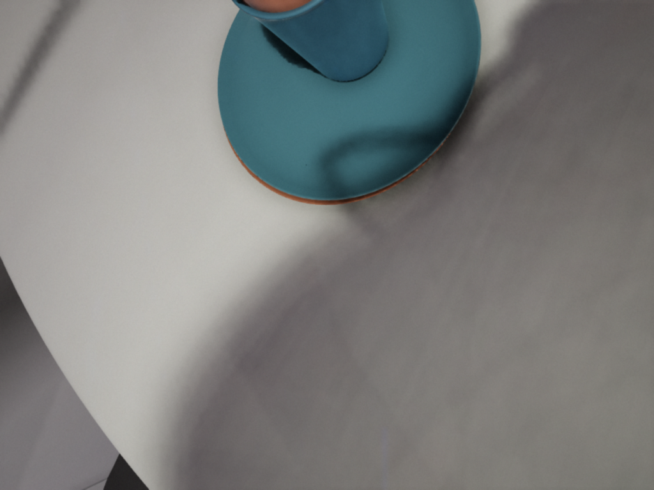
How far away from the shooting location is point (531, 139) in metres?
0.15

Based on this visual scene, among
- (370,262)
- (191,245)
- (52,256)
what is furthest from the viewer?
(52,256)

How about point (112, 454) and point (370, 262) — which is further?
point (112, 454)

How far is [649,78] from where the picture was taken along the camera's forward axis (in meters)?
0.14

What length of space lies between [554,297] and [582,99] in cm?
6.4

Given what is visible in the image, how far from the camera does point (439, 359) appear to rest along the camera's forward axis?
0.513 ft

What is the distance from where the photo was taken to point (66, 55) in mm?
234

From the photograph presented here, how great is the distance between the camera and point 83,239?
0.719 ft

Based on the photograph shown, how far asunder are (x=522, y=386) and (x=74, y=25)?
260 mm

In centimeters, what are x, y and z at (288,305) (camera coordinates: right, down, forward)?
(-1.5, 2.3, 17.8)

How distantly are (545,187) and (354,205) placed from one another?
0.06 m

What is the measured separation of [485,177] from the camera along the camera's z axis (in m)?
0.16

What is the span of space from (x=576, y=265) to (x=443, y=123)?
0.06 m

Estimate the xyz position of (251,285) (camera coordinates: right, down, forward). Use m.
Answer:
(-0.030, 0.016, 0.185)

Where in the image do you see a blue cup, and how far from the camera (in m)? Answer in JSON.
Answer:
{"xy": [331, 48], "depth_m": 0.141}

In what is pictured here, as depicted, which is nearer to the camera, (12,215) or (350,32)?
(350,32)

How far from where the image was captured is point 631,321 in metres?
0.14

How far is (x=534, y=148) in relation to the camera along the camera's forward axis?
151 millimetres
